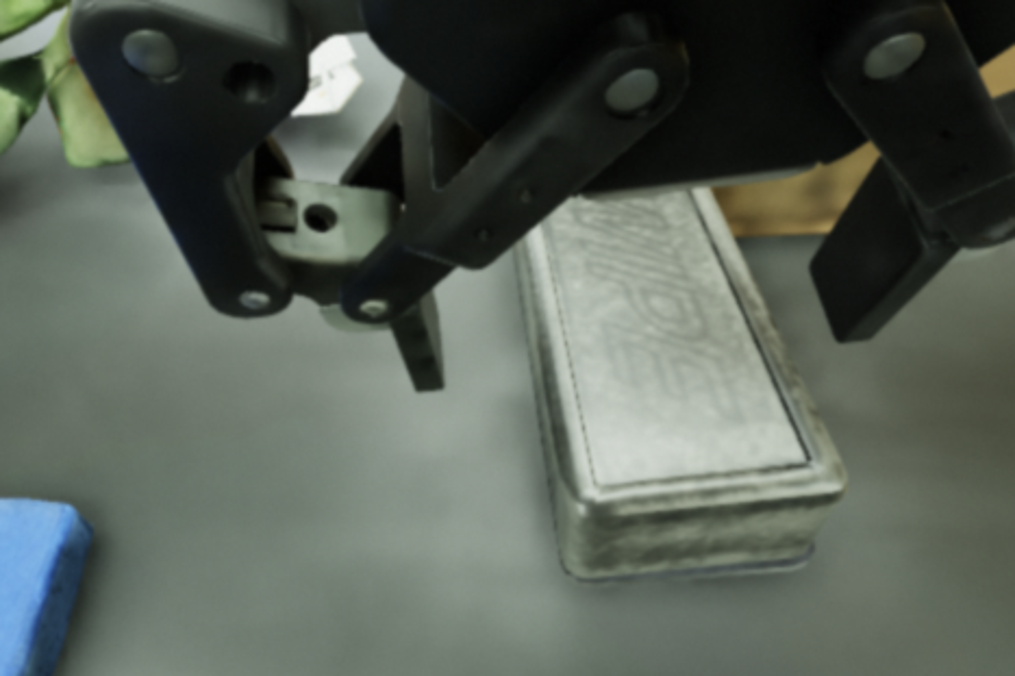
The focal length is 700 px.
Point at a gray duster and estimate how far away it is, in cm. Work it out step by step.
Pixel: (659, 485)
Endpoints: (537, 404), (795, 365)
Span in the image = √((795 − 537)² + (404 − 365)²) = 261 px
Real span ≈ 5.2 cm
Depth = focal length × real span ÷ span in the image = 700 × 5.2 ÷ 261 = 13.9 cm
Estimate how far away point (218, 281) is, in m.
0.109
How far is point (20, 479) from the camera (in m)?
0.193
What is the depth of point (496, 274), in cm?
21.8
